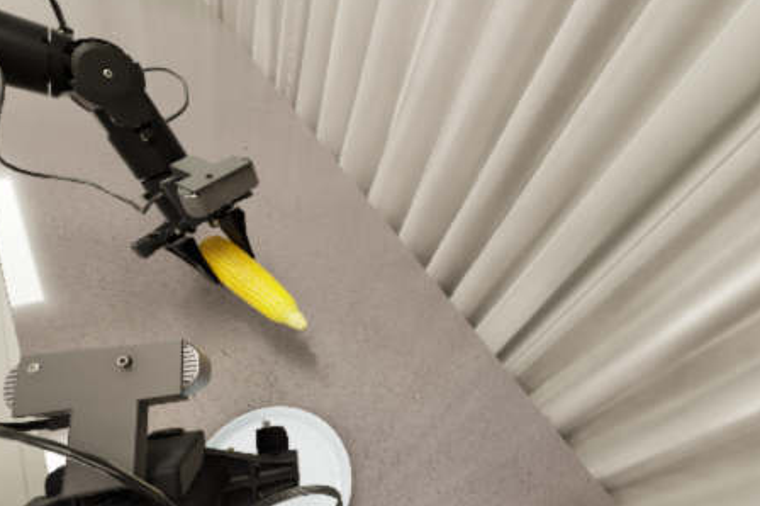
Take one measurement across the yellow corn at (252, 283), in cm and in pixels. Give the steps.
True span ≈ 16.4 cm
Edge pixels: (202, 241), (305, 327)
Span in pixels = √((305 − 202)² + (327 − 241)²) = 134 px
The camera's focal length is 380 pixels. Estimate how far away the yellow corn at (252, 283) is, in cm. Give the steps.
Depth = focal length × true span / span in pixels = 380 × 16.4 / 134 = 46.5 cm
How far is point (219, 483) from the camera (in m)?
0.23
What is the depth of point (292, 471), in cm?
24.1
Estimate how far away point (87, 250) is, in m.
0.53
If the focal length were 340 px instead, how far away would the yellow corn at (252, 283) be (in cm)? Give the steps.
Depth = focal length × true span / span in pixels = 340 × 16.4 / 134 = 41.6 cm
